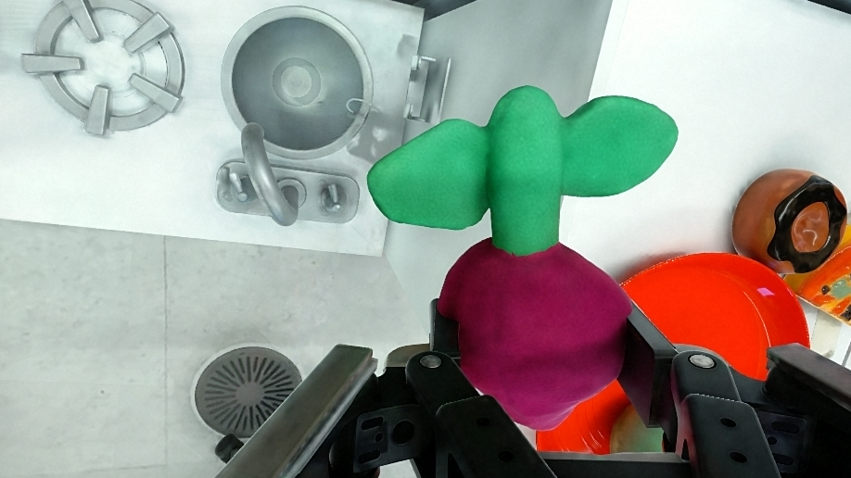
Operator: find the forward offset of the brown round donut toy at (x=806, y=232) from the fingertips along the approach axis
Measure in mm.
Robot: 124 mm.
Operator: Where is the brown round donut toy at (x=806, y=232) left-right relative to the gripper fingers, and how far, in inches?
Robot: Right: 7.0 in.
